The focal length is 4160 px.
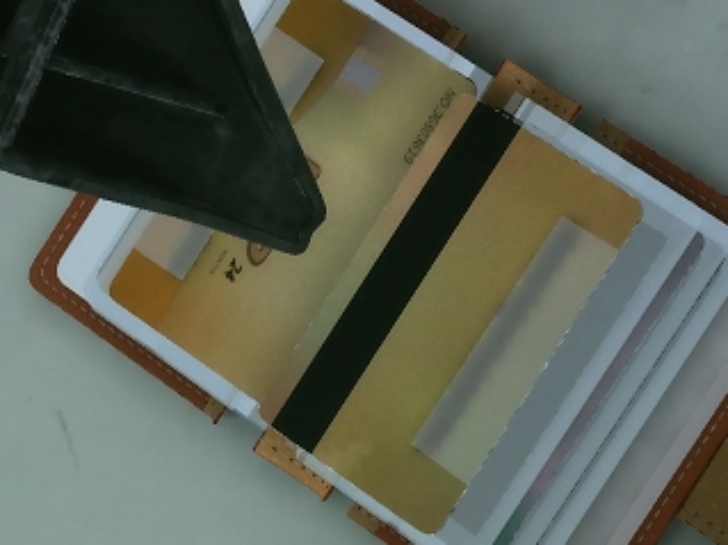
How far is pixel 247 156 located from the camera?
0.856 m

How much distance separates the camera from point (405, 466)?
0.901 metres

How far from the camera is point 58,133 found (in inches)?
33.14

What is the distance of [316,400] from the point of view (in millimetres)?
914

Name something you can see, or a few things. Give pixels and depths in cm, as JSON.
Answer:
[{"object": "card holder", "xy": [510, 386], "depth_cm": 89.5}]

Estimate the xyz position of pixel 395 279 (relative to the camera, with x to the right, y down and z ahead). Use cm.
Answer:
(0.7, 0.1, 91.3)

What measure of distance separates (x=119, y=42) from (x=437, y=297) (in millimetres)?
108

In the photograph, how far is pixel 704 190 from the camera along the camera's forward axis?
902 millimetres

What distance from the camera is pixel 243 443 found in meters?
0.941

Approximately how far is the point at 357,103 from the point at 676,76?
0.072 m

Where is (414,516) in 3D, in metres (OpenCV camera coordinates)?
(0.011, 0.053, 0.898)

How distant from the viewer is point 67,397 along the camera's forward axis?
96.5 centimetres

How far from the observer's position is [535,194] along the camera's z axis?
0.903 m

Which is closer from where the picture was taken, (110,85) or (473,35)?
(110,85)

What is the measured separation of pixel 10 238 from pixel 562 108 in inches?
5.65

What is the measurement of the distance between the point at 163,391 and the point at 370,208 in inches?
2.75
